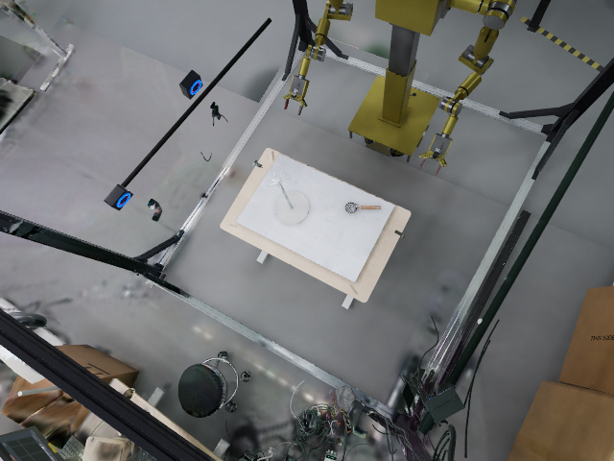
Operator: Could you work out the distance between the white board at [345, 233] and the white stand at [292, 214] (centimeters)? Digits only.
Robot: 34
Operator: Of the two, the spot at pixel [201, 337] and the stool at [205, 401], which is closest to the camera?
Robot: stool at [205, 401]
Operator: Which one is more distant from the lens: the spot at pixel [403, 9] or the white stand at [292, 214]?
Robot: white stand at [292, 214]
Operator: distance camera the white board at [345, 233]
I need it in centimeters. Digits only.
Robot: 227
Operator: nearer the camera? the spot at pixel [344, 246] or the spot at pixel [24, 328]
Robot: spot at pixel [24, 328]
